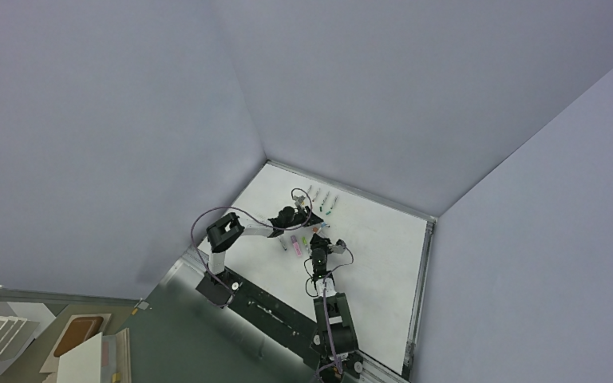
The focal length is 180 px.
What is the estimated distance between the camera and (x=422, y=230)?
3.257ft

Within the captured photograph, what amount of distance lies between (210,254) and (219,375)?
1.589 feet

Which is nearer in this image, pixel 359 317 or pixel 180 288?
pixel 359 317

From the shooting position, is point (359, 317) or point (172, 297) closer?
point (359, 317)

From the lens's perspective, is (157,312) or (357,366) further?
(157,312)

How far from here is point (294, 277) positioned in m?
0.91

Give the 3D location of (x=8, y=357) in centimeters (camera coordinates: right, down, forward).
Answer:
(-128.7, 71.5, 78.8)

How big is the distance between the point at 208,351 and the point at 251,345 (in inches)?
7.23

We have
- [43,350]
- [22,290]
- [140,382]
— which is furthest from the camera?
[43,350]

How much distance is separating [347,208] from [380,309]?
1.705 feet

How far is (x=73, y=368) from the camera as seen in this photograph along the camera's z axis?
2.264 feet

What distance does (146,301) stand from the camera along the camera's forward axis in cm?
89.5

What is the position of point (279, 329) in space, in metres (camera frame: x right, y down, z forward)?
(-0.117, 0.600, 0.796)

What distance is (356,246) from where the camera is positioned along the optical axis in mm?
971

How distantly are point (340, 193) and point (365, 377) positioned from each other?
83.9 centimetres

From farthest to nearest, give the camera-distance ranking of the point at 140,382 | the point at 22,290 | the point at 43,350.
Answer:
the point at 43,350 > the point at 140,382 > the point at 22,290

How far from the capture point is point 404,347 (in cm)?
73.5

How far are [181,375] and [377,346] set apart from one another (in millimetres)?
801

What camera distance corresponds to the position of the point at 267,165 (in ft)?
4.42

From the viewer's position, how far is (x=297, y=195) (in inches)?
46.59

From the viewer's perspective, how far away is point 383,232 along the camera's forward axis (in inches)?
39.52

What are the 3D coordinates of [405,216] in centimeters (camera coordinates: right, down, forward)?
(56.5, 14.4, 104.7)

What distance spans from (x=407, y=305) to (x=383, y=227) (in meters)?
0.37
